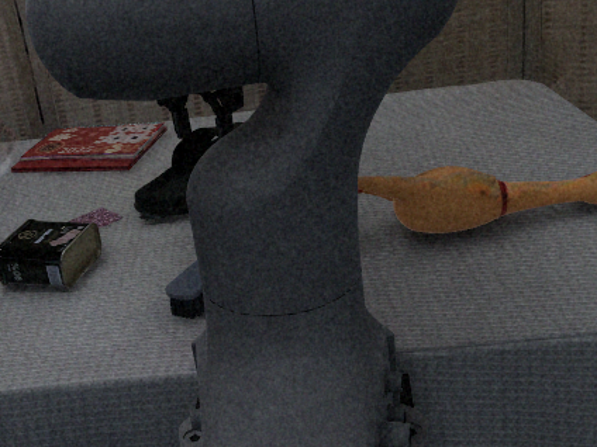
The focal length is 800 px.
(1) how far away is the dark rectangular tin at pixel (59, 253) from the red calendar at pixel (120, 146)
(1) 430 millimetres (2) 726 millimetres
Solution: (1) 430 millimetres
(2) I want to know how far the red calendar at pixel (120, 146) is from the camera.
(1) 2125 millimetres (2) 1278 millimetres (3) 3531 millimetres
Solution: (2) 1278 millimetres
(3) Would you say the rubber chicken at pixel (458, 207) or point (521, 127) is farther from the camera?
(1) the rubber chicken at pixel (458, 207) (2) point (521, 127)
Solution: (2) point (521, 127)
(4) For this image, is the dark rectangular tin at pixel (59, 253) less than 450 millimetres away from the camera?
(1) No (2) Yes
Solution: (1) No
(5) How much distance separates the camera from point (73, 76)?
(1) 824 millimetres (2) 436 millimetres
Solution: (2) 436 millimetres
(6) I want to know how far point (6, 300) is from the camera.
(1) 890 millimetres (2) 479 millimetres
Solution: (1) 890 millimetres
